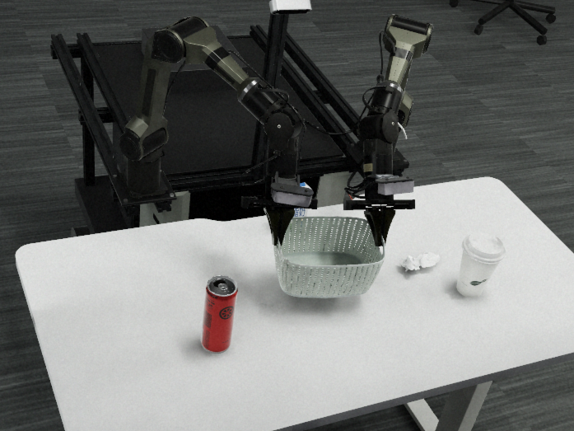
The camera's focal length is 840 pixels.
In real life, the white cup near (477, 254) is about 0.14 metres long.
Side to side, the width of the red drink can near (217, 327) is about 0.06 metres.
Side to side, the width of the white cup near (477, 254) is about 0.08 metres.
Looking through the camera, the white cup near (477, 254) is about 1.71 metres away.
